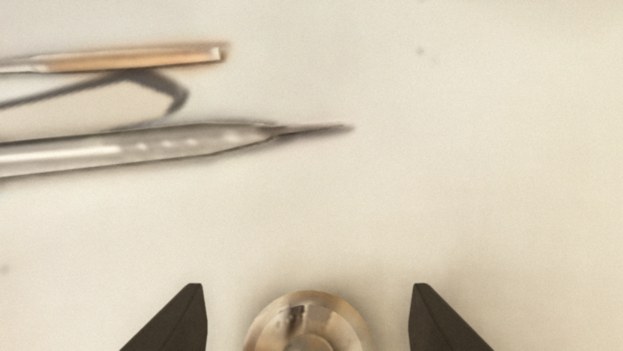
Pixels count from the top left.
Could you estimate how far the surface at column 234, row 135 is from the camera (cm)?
About 15.5 cm
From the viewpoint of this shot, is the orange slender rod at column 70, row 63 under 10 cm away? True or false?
False
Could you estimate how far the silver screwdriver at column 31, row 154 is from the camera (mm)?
About 148 mm
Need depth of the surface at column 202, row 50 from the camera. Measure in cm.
About 16.4 cm
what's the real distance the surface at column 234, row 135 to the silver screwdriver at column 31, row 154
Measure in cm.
About 5.7 cm
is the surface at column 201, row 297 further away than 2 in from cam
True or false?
True
